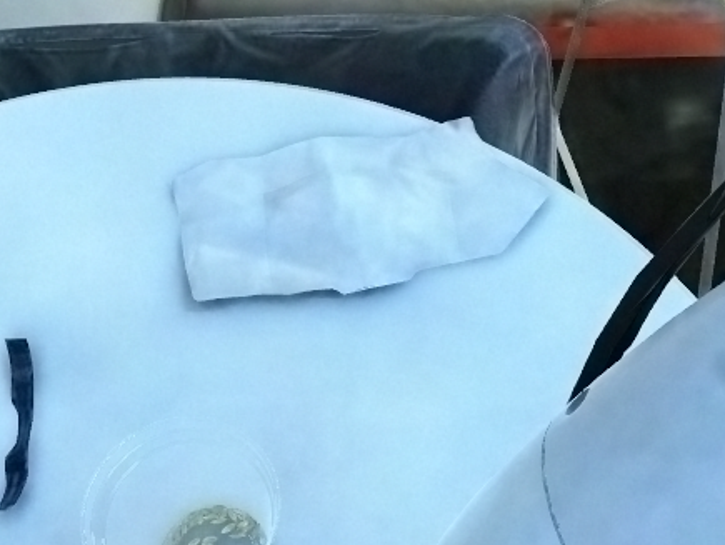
Need the closer of the point at (390,72) and the dark wavy strip at (20,382) to the camera. -> The dark wavy strip at (20,382)
Need the closer of the clear plastic container at (124,514) and the point at (182,55) to the camera. -> The clear plastic container at (124,514)
Need the closer of the point at (144,35) and the point at (74,127) to the camera. -> The point at (74,127)
Need the closer of the point at (184,69) and the point at (290,419) to the camera. -> The point at (290,419)
How far off is the point at (439,280) from whoever took this picture (millimeters)? -> About 828 millimetres
